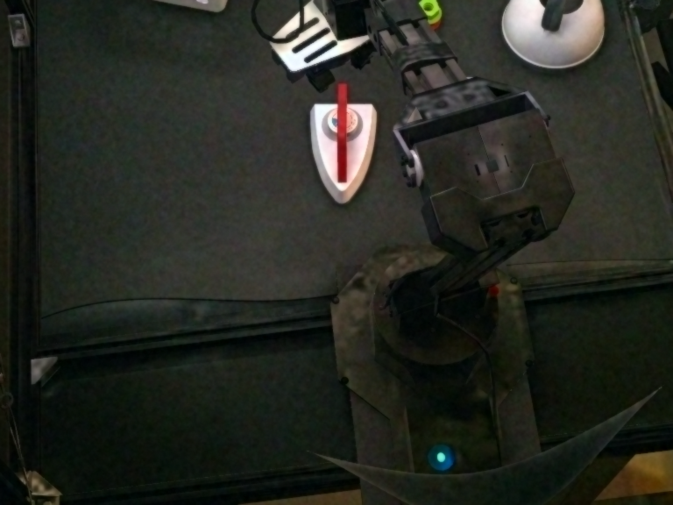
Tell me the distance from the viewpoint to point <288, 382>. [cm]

About 117.0 cm.

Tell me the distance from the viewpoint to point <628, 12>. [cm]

About 136.1 cm.

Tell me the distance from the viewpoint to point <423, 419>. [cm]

About 106.7 cm.

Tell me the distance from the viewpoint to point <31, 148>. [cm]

About 127.3 cm.

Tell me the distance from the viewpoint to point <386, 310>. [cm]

About 108.4 cm.

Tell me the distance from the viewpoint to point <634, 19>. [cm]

About 135.7 cm.

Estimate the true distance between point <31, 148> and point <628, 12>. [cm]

About 74.1 cm.

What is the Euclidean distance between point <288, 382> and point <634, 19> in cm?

About 62.5 cm.

